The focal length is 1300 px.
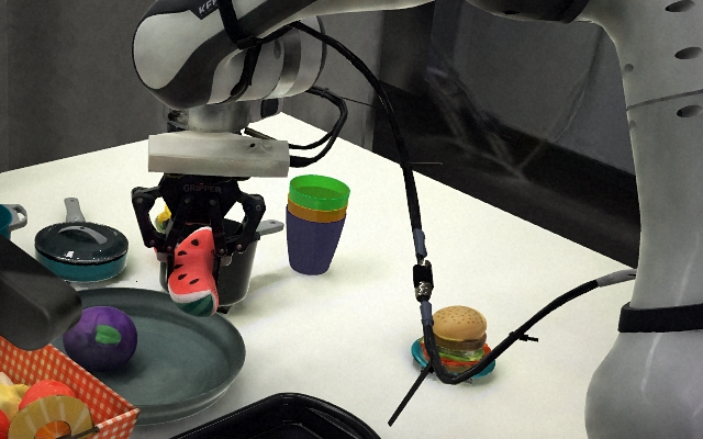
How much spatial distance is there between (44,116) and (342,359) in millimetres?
1213

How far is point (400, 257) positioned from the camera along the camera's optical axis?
5.769ft

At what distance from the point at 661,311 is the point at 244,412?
0.623 m

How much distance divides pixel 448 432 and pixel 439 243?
1.592 feet

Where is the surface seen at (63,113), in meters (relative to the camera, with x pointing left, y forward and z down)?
(0.561, 2.532, -0.206)

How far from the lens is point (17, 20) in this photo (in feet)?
7.605

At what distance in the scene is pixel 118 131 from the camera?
260.1cm

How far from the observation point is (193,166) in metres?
1.217

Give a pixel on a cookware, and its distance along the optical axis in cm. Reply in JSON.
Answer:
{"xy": [69, 236], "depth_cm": 159.3}

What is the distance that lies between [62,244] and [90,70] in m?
1.000

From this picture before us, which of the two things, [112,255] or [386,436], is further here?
[112,255]

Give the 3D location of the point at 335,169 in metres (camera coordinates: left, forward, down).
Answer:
(0.025, 2.021, -0.078)

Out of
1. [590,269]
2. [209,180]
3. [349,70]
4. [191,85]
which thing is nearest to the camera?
[191,85]

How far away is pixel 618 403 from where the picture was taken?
2.494 feet

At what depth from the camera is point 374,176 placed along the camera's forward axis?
201.7cm

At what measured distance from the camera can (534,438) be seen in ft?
4.550

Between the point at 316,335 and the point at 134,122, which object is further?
the point at 134,122

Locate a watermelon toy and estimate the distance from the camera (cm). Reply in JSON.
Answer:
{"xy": [196, 297], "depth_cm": 129.5}

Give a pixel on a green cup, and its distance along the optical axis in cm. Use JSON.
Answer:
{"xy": [300, 193], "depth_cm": 161.6}

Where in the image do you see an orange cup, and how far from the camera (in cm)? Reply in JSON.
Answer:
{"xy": [310, 216], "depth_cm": 162.2}

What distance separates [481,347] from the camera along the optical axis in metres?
1.478
